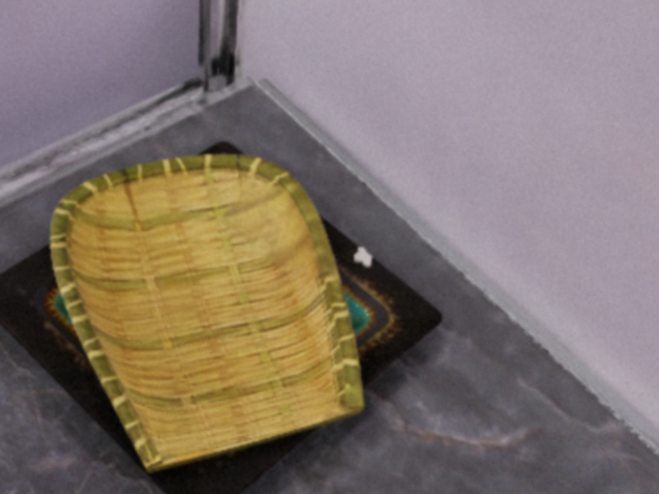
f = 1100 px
**I want the one farther from the camera, the woven tray near (200, 349) or pixel (309, 130). Tell me briefly.**
Of the two, the woven tray near (200, 349) and pixel (309, 130), the farther is pixel (309, 130).

**How far off is pixel (593, 423) from whoever took this picture? Tell me briefly.**
In camera coordinates, pixel (593, 423) has a depth of 69.1 centimetres.

**Let me check the distance from pixel (14, 316) to the woven tray near (200, 349). Tell me briefly.**
distance from pixel (14, 316) to the woven tray near (200, 349) is roughly 11.2 centimetres

**From where this photo was taken, how far away is pixel (44, 321)? Tell me briefly.**
The depth of pixel (44, 321) is 66.1 centimetres.

**Tell me how far into the scene pixel (14, 316) sits, measured from the camera. Tell me briefly.**
From the lens, pixel (14, 316) is about 65.9 centimetres away.

**How far is it from pixel (221, 389) over to pixel (42, 198)? Tell me briefly.**
Pixel (221, 389) and pixel (42, 198) are 20.5 centimetres apart.

